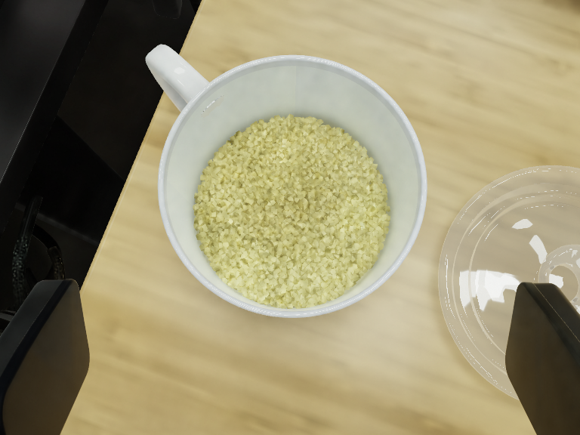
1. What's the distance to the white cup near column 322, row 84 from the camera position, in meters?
Approximately 0.183m.
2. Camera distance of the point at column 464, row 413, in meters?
Approximately 0.233m.
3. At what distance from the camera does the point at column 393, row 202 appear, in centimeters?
Approximately 19.9cm.
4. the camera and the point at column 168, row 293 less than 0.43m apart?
Yes.
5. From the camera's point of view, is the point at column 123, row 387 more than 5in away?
Yes.
